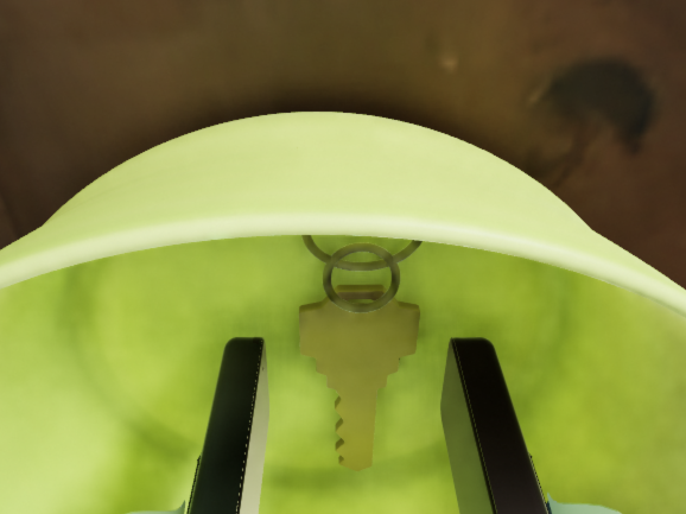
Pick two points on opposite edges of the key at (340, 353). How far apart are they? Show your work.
Physical size ≈ 2.0 cm
Edge pixels: (300, 352), (408, 355)
Size in the image = √((408 − 300)² + (355 − 352)²) = 108 px
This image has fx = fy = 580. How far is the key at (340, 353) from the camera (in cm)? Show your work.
Depth = focal length × physical size / size in the image = 580 × 2.0 / 108 = 10.7 cm
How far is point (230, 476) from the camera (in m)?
0.076
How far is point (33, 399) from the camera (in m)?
0.102
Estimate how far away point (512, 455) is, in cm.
7.9
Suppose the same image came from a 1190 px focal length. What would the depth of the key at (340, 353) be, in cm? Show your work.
Depth = focal length × physical size / size in the image = 1190 × 2.0 / 108 = 22.0 cm
